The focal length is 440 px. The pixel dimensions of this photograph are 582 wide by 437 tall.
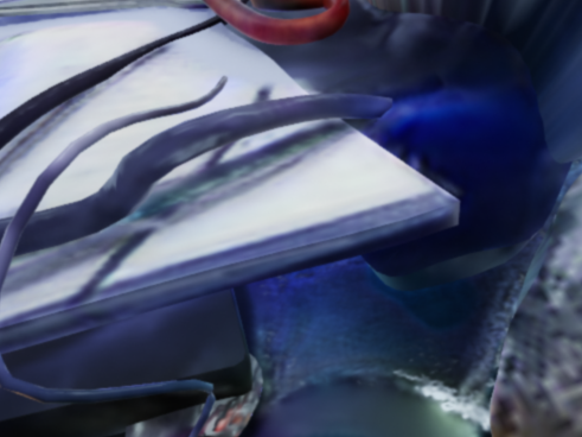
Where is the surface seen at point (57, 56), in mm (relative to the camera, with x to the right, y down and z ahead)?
(-81, -53, 166)

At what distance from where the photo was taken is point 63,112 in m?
0.138

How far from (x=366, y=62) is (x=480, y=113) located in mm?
45

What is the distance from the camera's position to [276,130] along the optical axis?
134 mm

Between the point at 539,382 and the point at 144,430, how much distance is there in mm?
120

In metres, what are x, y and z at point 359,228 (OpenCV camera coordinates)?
(0.015, 0.003, 0.094)

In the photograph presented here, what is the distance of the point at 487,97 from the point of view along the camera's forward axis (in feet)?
0.495

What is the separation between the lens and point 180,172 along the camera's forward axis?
116 millimetres

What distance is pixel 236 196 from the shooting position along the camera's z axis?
0.107 m

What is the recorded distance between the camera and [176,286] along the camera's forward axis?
84mm

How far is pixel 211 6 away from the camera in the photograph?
0.199m

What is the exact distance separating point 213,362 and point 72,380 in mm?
40

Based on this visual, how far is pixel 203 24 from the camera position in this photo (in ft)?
0.661

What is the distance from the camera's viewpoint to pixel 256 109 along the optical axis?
9.6 cm

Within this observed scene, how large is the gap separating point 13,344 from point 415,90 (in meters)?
0.127

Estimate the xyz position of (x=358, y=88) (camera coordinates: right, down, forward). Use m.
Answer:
(0.022, -0.040, 0.150)
